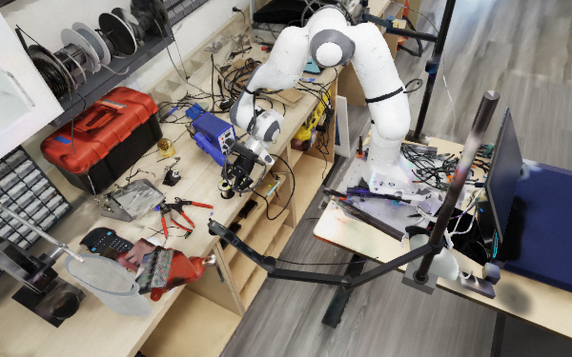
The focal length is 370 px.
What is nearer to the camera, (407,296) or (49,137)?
(49,137)

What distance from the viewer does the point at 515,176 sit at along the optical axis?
123.9 centimetres

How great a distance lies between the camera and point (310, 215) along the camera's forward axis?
8.243 feet

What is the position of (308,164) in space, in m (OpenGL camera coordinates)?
(0.159, 0.100, -2.636)

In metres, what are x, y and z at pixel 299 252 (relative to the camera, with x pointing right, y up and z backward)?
(0.087, -0.466, -2.332)

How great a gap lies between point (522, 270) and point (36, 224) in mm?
1627

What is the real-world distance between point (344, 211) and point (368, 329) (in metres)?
0.939

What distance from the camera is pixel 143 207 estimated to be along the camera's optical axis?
140.8 centimetres

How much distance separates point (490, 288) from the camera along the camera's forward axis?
1139mm

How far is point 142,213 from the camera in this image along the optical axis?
4.576ft

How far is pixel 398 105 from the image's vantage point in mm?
1117

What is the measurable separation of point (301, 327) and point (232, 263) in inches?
20.78

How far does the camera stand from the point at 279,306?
2115 millimetres

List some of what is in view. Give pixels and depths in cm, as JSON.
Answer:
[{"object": "heat gun", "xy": [203, 142], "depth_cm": 150.0}, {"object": "dark blue slab", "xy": [561, 214], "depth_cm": 119.1}]

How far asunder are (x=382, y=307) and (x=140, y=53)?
1784 millimetres

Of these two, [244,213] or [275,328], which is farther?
[275,328]

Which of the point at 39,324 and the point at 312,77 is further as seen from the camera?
the point at 312,77

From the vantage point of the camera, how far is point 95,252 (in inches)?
50.36
